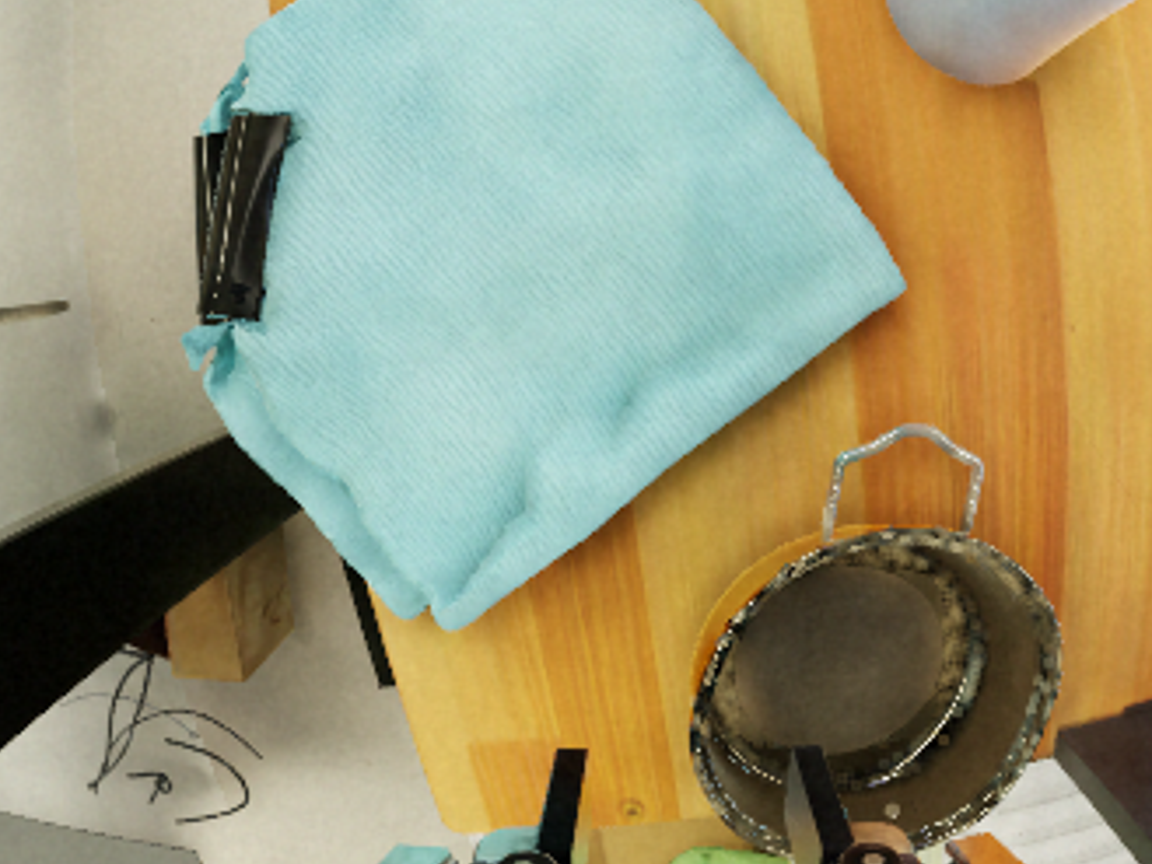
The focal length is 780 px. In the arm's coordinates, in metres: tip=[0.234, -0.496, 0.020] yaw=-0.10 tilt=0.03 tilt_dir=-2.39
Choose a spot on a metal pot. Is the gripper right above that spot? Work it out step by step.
Metal pot: pixel (887, 704)
Where the gripper would land: (684, 680)
Offset right in the image ≈ 0.059 m
Offset up in the image ≈ -0.008 m
Image right, in the arm's axes = (cos(yaw), sin(yaw)) = (cos(-0.10), sin(-0.10)) = (0.995, -0.100)
Image up, in the arm's axes = (-sin(yaw), cos(yaw)) = (0.100, 0.995)
Move = offset right · image right + offset up · image up = 0.059 · (0.995, -0.100) + (-0.008) · (0.100, 0.995) = (0.058, -0.014) m
Target = tip + move = (0.234, -0.496) + (0.058, -0.014) = (0.292, -0.510) m
Length of the move = √(0.058² + (-0.014)²) = 0.060 m
Lined up (within 0.02 m)? 0.060 ≥ 0.02, so no
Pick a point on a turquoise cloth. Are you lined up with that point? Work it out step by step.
Turquoise cloth: pixel (523, 145)
Where the gripper would land: (684, 680)
Offset right in the image ≈ -0.038 m
Offset up in the image ≈ 0.140 m
Image right, in the arm's axes = (cos(yaw), sin(yaw)) = (cos(-0.10), sin(-0.10)) = (0.995, -0.100)
Image up, in the arm's axes = (-sin(yaw), cos(yaw)) = (0.100, 0.995)
Move = offset right · image right + offset up · image up = -0.038 · (0.995, -0.100) + 0.140 · (0.100, 0.995) = (-0.024, 0.143) m
Target = tip + move = (0.234, -0.496) + (-0.024, 0.143) = (0.210, -0.353) m
Length of the move = √((-0.024)² + 0.143²) = 0.145 m
Lined up (within 0.02 m)? 0.145 ≥ 0.02, so no
